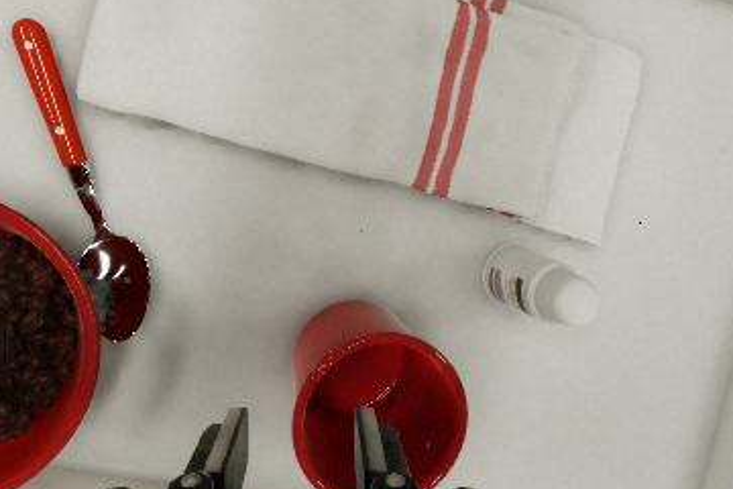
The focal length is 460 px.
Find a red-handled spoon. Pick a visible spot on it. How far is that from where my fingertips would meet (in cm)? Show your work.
Where the fingertips would meet: pixel (302, 434), depth ~ 16.6 cm
Red-handled spoon: pixel (125, 263), depth ~ 28.1 cm
Forward = object depth - fingertip depth = 28.1 - 16.6 = 11.5 cm
Right of the fingertips ~ -11.4 cm
Down from the fingertips ~ -4.1 cm
Distance = sqrt(forward**2 + right**2 + down**2) = sqrt(11.5**2 + (-11.4)**2 + (-4.1)**2) = 16.7 cm
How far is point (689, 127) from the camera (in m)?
0.34
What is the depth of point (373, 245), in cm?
30.7
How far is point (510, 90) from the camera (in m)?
0.30
